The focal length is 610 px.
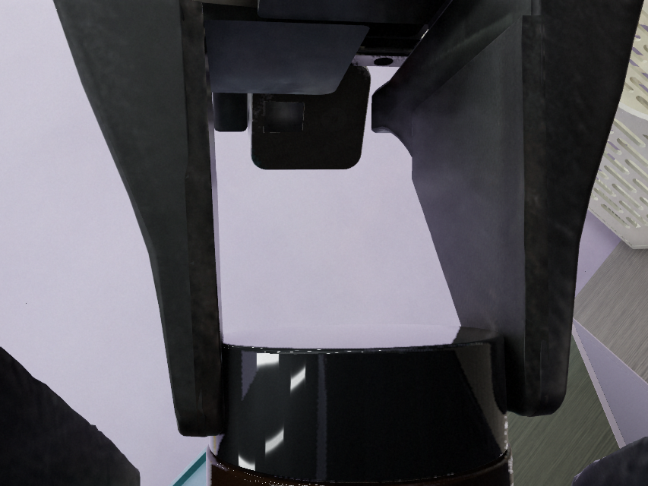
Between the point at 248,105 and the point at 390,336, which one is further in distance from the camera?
the point at 248,105

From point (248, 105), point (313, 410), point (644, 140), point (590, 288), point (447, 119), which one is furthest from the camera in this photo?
point (590, 288)

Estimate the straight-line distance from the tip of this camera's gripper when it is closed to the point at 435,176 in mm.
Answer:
56

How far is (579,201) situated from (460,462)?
41 mm

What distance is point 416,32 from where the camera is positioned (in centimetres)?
17.5

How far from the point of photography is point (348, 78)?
0.211 meters

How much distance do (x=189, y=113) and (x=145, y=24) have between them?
13 millimetres

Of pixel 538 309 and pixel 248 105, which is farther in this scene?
pixel 248 105

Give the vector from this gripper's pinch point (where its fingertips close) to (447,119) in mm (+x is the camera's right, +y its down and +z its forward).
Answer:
(17, -59, 18)

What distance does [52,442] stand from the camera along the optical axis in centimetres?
6.4

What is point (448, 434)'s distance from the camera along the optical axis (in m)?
0.075

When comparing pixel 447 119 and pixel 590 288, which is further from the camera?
pixel 590 288

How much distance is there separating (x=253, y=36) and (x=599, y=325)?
387mm

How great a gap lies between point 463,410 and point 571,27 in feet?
0.192

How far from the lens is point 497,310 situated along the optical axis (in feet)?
0.310

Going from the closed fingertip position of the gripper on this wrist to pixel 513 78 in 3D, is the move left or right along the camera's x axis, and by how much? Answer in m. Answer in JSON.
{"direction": "right", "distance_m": 0.021}

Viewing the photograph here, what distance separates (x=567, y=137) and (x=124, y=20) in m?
0.065

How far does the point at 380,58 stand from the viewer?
0.178 m

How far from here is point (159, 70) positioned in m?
0.081

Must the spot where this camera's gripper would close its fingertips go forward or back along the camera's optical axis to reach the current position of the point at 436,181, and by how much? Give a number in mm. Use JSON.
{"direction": "forward", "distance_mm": 22}

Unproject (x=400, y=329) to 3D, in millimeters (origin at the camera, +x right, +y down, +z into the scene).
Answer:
(12, 14, 99)

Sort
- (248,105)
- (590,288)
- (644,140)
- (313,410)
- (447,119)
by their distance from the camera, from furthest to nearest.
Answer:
(590,288) → (644,140) → (248,105) → (447,119) → (313,410)

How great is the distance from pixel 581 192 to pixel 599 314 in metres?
0.408

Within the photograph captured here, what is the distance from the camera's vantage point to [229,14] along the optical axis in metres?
0.135

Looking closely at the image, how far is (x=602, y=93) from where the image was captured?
3.59 inches

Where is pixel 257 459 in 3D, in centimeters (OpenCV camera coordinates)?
(-0.8, 2.7, 7.6)

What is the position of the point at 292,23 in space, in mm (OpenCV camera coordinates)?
(-7, -50, 137)
